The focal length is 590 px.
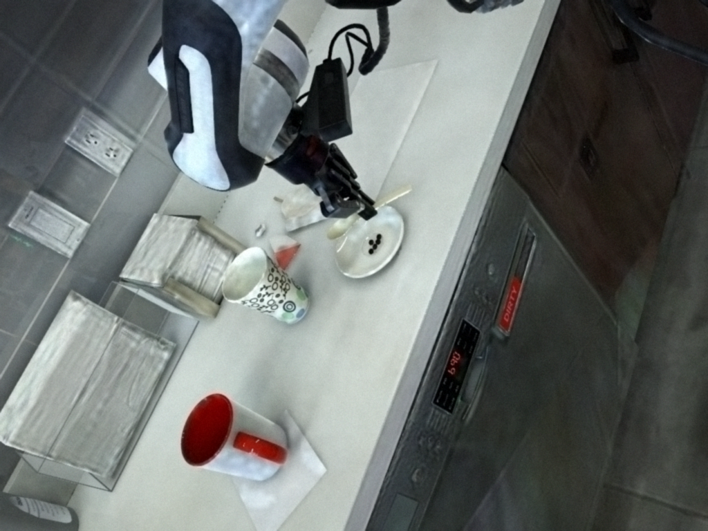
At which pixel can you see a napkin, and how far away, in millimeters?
(263, 495), 771 millimeters

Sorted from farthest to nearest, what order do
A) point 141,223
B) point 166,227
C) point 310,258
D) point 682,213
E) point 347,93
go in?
1. point 682,213
2. point 141,223
3. point 166,227
4. point 310,258
5. point 347,93

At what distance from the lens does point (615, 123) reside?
118.4 cm

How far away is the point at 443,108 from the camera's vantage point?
0.932 meters

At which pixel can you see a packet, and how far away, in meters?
(285, 244), 1.002 meters

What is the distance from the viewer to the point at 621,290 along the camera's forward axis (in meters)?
1.277

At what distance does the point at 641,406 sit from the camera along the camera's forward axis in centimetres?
136.3

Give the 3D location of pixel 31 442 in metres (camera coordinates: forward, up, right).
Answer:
(0.898, -0.269, -0.489)

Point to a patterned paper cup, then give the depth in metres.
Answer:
[241,286], 0.885 metres

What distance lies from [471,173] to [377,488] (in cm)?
43.5

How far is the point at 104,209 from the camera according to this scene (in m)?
1.058

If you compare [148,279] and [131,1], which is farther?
[131,1]

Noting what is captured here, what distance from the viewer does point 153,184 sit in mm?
1119

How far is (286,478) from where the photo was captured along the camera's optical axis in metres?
0.762

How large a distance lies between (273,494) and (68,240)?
22.40 inches

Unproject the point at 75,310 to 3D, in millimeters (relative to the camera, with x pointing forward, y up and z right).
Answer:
(952, -73, -447)

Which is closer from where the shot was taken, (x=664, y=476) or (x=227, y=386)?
(x=227, y=386)

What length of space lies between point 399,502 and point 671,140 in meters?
1.156

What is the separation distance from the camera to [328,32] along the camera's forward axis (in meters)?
1.295

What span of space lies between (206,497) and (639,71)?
1.171 meters
